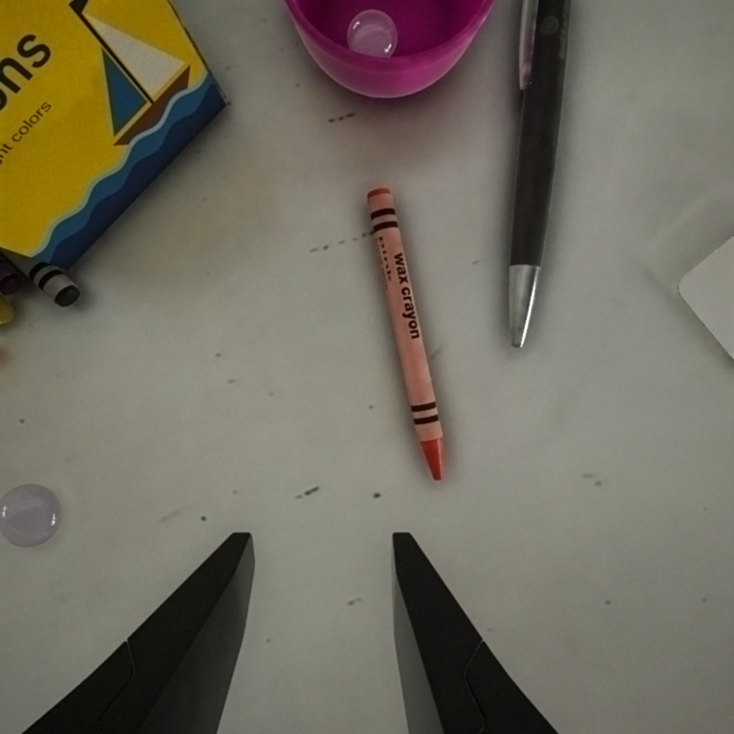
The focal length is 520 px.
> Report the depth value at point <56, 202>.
~13.9 cm
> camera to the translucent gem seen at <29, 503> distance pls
~15.8 cm
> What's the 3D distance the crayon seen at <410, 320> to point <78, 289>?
~10.6 cm
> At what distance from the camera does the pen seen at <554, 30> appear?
~15.6 cm
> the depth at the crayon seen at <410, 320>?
~15.9 cm
